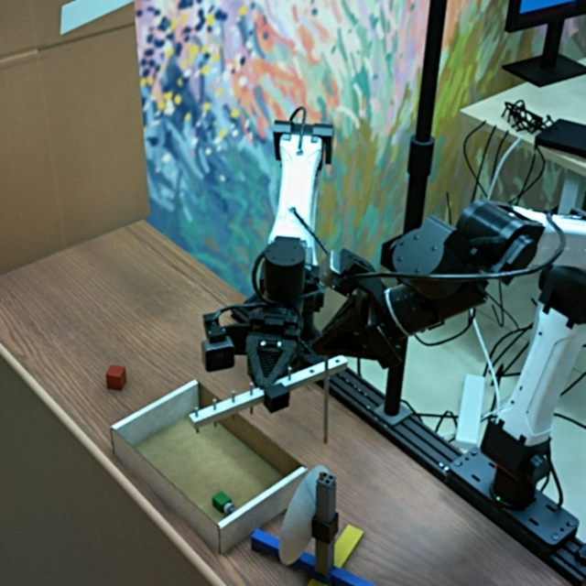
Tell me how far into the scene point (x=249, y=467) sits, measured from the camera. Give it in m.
1.52
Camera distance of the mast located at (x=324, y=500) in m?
1.24
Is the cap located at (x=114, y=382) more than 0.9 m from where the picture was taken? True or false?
True
